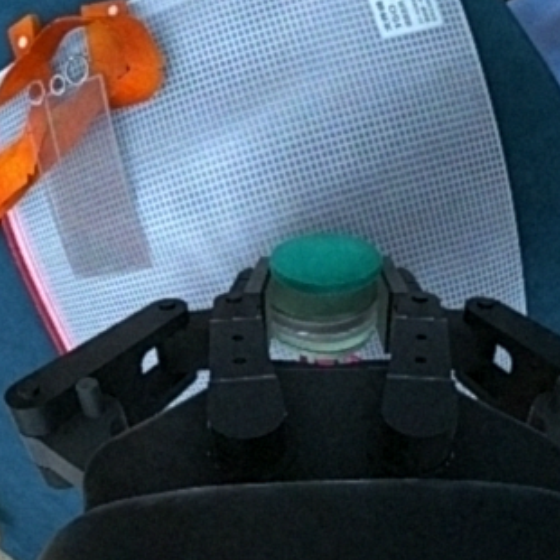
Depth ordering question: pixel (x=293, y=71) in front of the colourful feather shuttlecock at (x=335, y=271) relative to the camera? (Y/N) N
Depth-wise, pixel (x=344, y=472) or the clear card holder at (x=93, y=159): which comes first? Pixel (x=344, y=472) is nearer the lens.
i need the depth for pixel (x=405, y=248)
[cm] Roughly 17.0 centimeters.
